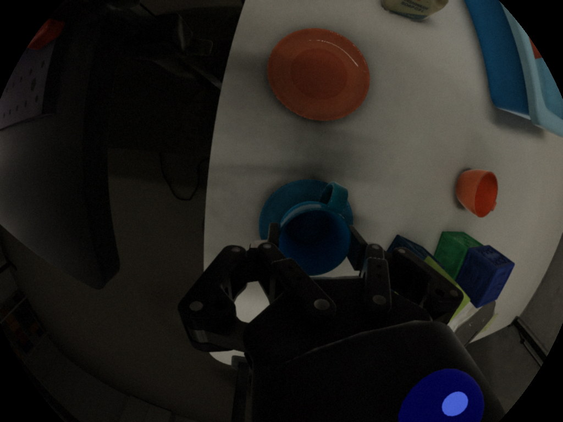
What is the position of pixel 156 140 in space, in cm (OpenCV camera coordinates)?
(-43.2, -24.5, 60.7)

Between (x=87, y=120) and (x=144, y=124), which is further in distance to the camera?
(x=144, y=124)

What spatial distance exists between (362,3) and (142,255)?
4.348 feet

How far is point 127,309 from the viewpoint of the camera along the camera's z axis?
1.17 metres

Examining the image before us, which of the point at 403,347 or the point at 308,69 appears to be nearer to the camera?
the point at 403,347

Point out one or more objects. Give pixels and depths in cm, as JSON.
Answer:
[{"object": "blue block", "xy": [484, 281], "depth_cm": 14.3}, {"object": "orange cup", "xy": [468, 186], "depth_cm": 17.5}, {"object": "blue cup", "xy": [314, 230], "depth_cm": 19.0}, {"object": "orange plate", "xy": [322, 66], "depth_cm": 16.2}]

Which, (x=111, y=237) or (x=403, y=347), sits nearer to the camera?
(x=403, y=347)

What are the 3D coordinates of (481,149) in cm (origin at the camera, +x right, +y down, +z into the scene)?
(27.9, -8.6, 18.7)

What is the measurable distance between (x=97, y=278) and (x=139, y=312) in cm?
155.2

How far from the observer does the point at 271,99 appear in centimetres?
17.7

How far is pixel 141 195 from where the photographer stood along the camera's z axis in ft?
2.88

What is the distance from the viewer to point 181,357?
135.8 centimetres

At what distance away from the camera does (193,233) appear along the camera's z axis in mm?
945

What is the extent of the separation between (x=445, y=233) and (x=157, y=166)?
1.03 meters

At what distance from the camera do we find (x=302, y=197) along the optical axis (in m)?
0.21

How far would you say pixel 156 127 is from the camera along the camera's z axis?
1.941 ft

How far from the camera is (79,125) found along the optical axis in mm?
75

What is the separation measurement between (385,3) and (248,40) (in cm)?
15.9
